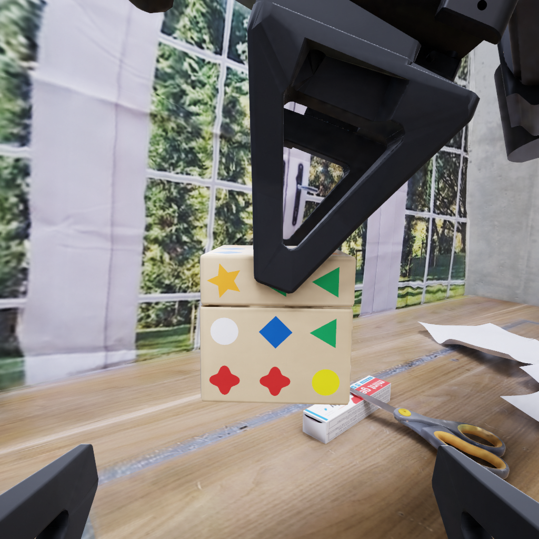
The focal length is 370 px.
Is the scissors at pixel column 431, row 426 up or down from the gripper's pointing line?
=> Move the gripper down.
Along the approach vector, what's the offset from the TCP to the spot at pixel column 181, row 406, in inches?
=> Something like 13.1 in.
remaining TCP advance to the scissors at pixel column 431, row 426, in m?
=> That'd be 0.258 m.
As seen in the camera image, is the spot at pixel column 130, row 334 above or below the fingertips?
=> In the camera image, the spot at pixel column 130, row 334 is above the fingertips.
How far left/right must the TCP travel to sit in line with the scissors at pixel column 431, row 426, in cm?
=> Close to 18.3 cm to the right.
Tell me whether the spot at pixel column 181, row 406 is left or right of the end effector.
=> That's left.
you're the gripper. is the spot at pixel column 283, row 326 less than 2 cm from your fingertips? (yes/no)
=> no
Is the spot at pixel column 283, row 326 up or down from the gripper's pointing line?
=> It's up.
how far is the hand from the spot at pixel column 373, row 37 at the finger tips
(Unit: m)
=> About 0.117 m.
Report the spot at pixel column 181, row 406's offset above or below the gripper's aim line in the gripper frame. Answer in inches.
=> Go 9.8 in down.
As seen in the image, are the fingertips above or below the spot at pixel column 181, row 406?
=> The fingertips appear below the spot at pixel column 181, row 406 in the image.
